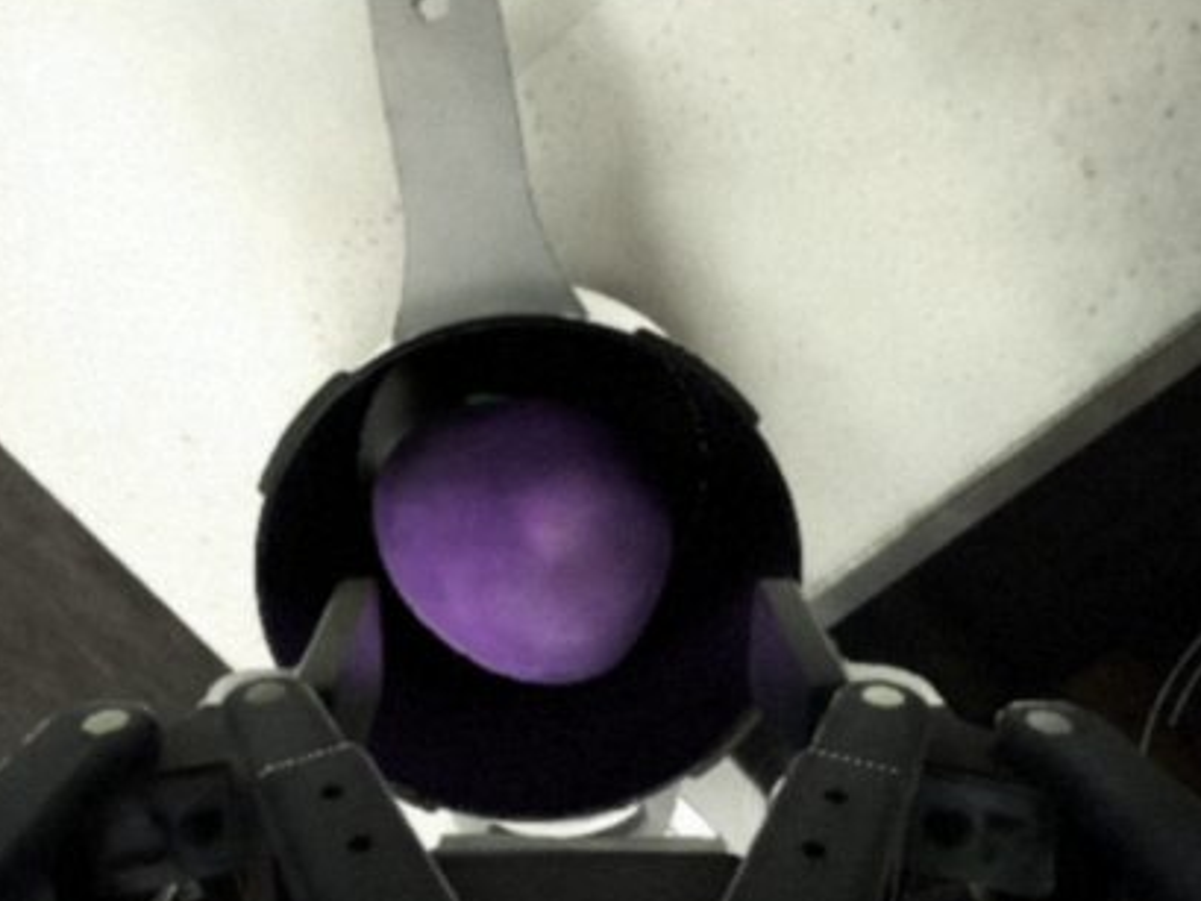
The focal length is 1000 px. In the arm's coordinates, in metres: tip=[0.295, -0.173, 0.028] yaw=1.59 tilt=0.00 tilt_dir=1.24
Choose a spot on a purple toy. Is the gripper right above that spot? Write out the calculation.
Purple toy: pixel (553, 535)
Where the gripper would land: (560, 519)
Gap right in the image ≈ -0.001 m
Gap up in the image ≈ -0.003 m
Image right, in the arm's axes = (cos(yaw), sin(yaw)) = (cos(1.59), sin(1.59)) = (-0.019, 1.000)
Image up, in the arm's axes = (-sin(yaw), cos(yaw)) = (-1.000, -0.019)
Move = gap right × image right + gap up × image up = -0.001 × (-0.019, 1.000) + (-0.003) × (-1.000, -0.019) = (0.003, -0.001) m
Target = tip + move = (0.295, -0.173) + (0.003, -0.001) = (0.298, -0.174) m
Distance to move = √(0.003² + (-0.001)²) = 0.003 m
Lined up (within 0.02 m)? 0.003 < 0.02, so yes
